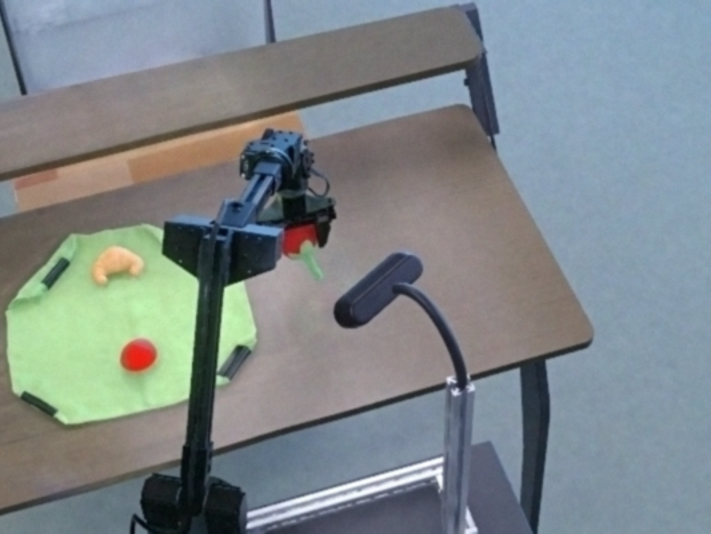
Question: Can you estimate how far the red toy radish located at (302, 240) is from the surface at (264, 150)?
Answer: approx 0.7 feet

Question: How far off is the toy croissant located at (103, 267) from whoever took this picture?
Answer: 5.4 feet, roughly.

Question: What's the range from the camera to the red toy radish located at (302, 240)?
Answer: It's about 5.2 feet away.

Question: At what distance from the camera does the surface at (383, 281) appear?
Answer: Estimated at 3.7 feet.

